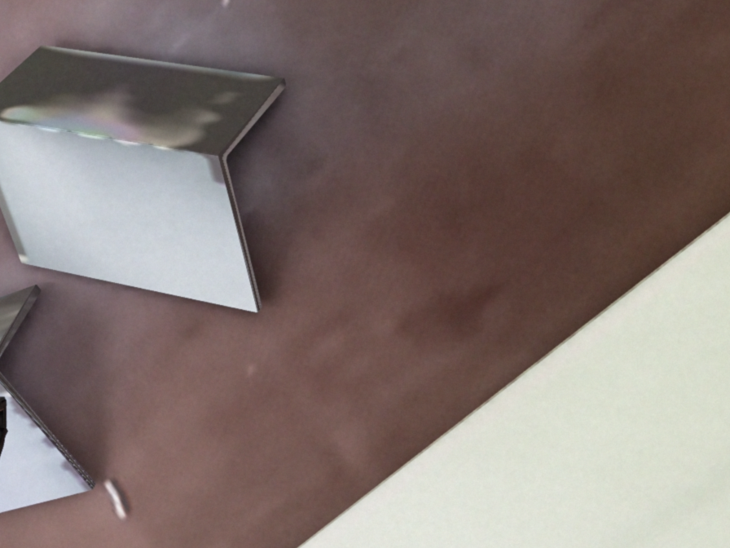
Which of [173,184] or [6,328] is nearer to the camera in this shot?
[173,184]

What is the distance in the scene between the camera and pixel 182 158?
21.0 cm

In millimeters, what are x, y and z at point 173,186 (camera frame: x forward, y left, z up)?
(216, 35, 16)

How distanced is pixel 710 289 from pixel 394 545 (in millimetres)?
61

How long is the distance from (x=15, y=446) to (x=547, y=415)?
0.12 meters

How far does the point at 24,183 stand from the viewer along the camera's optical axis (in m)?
0.23

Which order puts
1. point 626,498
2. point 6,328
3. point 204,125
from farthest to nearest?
point 6,328, point 204,125, point 626,498

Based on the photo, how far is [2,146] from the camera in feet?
0.75

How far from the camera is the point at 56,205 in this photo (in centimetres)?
23.4

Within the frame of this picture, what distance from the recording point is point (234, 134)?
21.1 cm

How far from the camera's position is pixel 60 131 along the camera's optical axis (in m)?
0.22

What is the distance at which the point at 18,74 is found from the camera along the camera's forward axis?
23.7 centimetres

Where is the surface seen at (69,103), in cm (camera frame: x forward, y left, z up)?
(22.6, 5.6, 3.2)

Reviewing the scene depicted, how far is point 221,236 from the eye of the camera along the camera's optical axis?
21.9 cm

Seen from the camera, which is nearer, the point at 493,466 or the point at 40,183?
the point at 493,466

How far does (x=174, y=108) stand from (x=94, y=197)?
0.080ft

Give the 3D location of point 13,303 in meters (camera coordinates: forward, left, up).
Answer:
(0.249, 0.074, -0.006)

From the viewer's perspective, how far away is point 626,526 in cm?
16.5

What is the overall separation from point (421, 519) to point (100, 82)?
109 millimetres

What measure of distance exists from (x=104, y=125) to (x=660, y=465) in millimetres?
117

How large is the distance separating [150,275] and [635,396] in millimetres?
109

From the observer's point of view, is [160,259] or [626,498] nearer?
[626,498]

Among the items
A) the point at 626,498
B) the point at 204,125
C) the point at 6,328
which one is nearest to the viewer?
the point at 626,498
